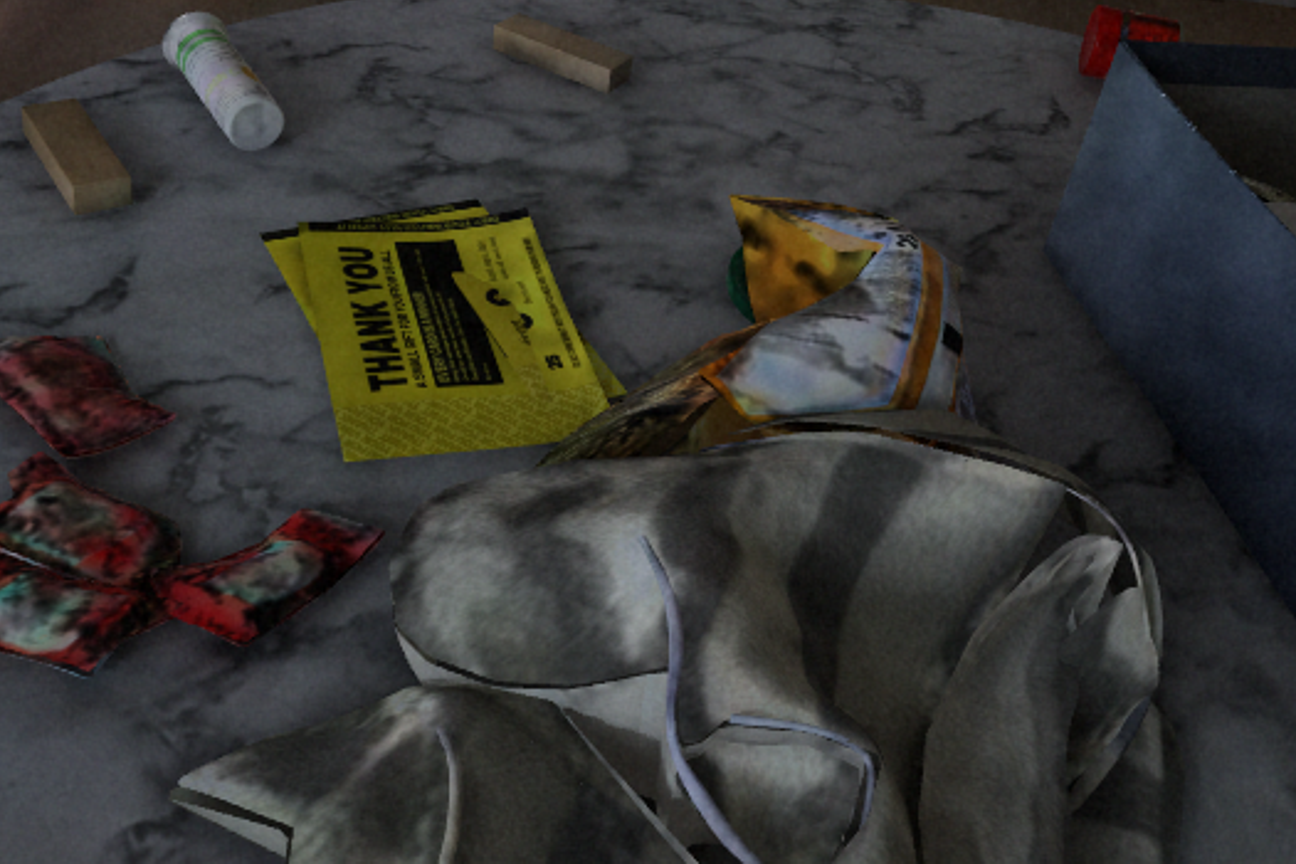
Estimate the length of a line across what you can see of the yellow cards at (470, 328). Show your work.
True size: about 10.3 cm
Endpoints: (321, 342), (572, 320)
Size in pixels = sqrt((572 - 321)^2 + (342 - 320)^2) = 252 px
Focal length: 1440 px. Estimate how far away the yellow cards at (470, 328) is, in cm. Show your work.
Distance = focal length * true size / size in pixels = 1440 * 10.3 / 252 = 58.9 cm
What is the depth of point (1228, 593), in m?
0.530
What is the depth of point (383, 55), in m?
0.784
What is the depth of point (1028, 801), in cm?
39.5
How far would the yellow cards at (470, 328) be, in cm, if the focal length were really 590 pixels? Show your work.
Distance = focal length * true size / size in pixels = 590 * 10.3 / 252 = 24.1 cm
